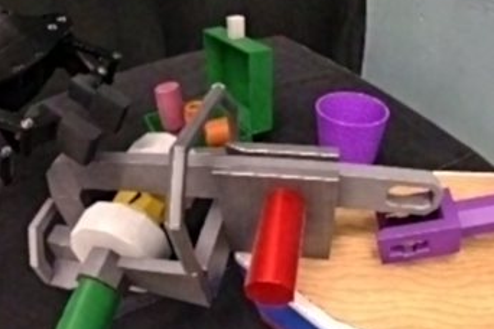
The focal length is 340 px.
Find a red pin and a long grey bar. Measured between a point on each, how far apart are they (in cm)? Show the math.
Red pin: pixel (278, 280), depth ≈ 10.0 cm
Long grey bar: pixel (357, 186), depth ≈ 13.6 cm
Gap in the image plane ≈ 4.3 cm
Depth gap = 13.6 - 10.0 = 3.6 cm
Distance = sqrt(gap in the image plane^2 + depth gap^2) = sqrt(4.3^2 + 3.6^2) = 5.6 cm
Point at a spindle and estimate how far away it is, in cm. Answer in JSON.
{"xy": [88, 322], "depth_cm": 11.0}
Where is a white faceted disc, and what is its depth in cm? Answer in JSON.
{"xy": [109, 233], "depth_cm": 12.4}
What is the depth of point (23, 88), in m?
0.112
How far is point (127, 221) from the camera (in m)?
0.131
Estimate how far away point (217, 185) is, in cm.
13.4
